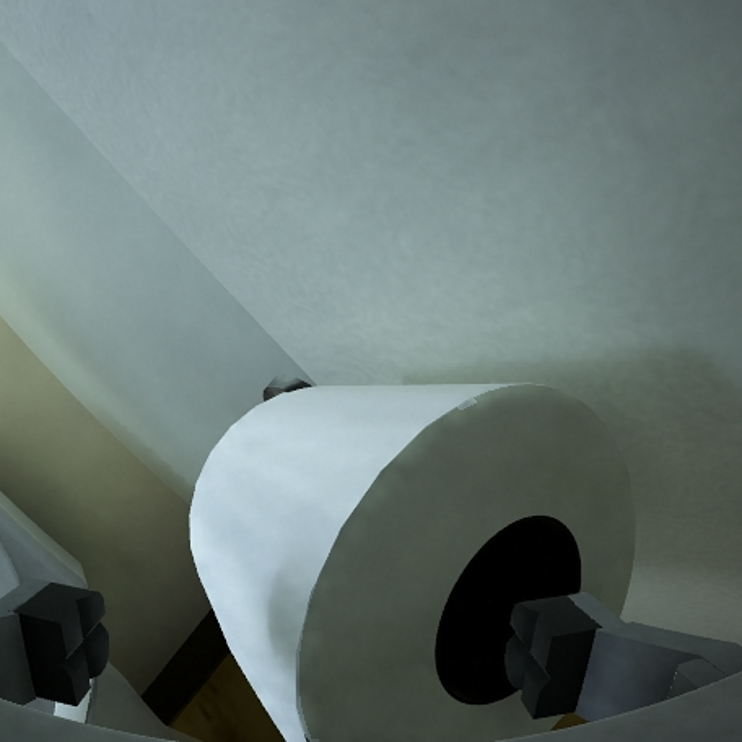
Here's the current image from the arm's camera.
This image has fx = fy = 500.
### Would the tool's pointing direction hit within 40 mm of the point at (x=508, y=545)? Return a boolean.
false

### The point at (x=445, y=438) is on the left or the right of the end effector?
right

### What's the distance from the claw tips to the point at (x=311, y=474)? Report lengths in mm. Number only.
34

### Would moving the gripper 80 mm in its pointing direction leave it still before the point at (x=508, y=545)? Return a boolean.
false

### What's the camera depth reading for the point at (x=445, y=438)? Report lengths in mm. Number only.
89

